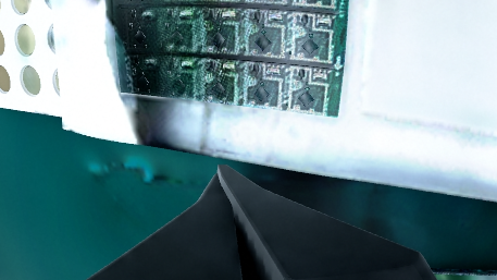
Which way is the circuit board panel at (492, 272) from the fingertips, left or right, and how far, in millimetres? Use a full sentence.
Centering the tool tip on the circuit board panel at (492, 272) calls for a sideways translation of 181 mm to the right.
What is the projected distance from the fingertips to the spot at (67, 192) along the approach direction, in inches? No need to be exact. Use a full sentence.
Counting only the direction the gripper points, the spot at (67, 192) is ahead of the jaw tips by 5 in.
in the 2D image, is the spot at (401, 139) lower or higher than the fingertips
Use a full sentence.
In the 2D image, the spot at (401, 139) appears higher than the fingertips.
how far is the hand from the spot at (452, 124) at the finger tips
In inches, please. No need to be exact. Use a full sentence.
The Euclidean distance from the gripper fingertips to the spot at (452, 124) is 4 in.
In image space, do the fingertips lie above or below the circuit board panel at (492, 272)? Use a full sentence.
The fingertips appear above the circuit board panel at (492, 272) in the shot.
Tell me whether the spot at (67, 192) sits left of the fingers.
Yep
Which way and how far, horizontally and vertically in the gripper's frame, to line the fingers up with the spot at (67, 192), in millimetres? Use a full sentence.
To center the spot at (67, 192) on the tool axis, the gripper moves 114 mm to the left and 97 mm down.
